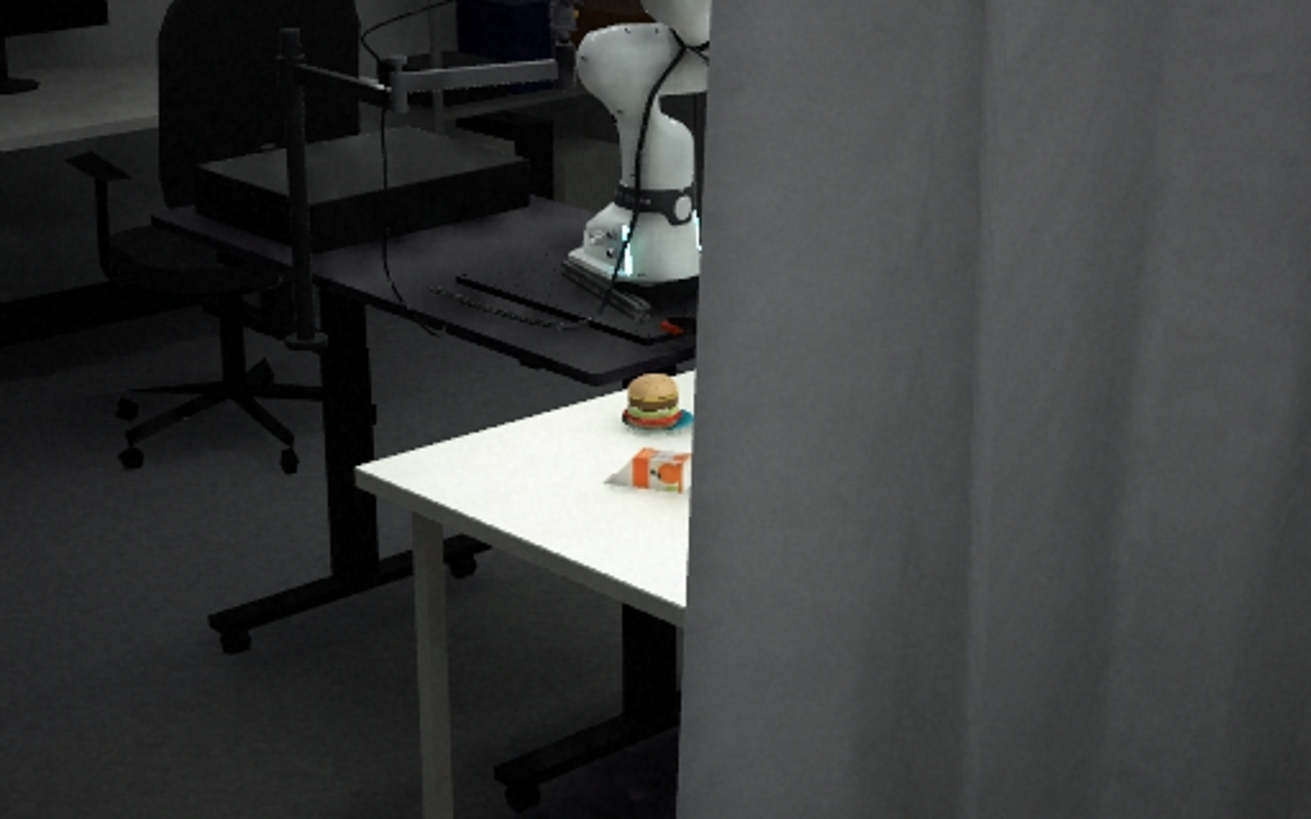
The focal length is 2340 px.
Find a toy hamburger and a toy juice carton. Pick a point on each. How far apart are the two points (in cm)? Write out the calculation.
Toy hamburger: pixel (649, 397), depth ≈ 315.2 cm
Toy juice carton: pixel (669, 474), depth ≈ 294.6 cm
Difference in the image plane ≈ 10.1 cm
Depth difference = 315.2 - 294.6 = 20.6 cm
Straight-line distance = √(difference in the image plane² + depth difference²) = √(10.1² + 20.6²) = 22.9 cm
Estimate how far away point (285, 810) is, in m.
3.790
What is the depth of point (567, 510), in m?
2.894
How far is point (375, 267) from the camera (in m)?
3.869
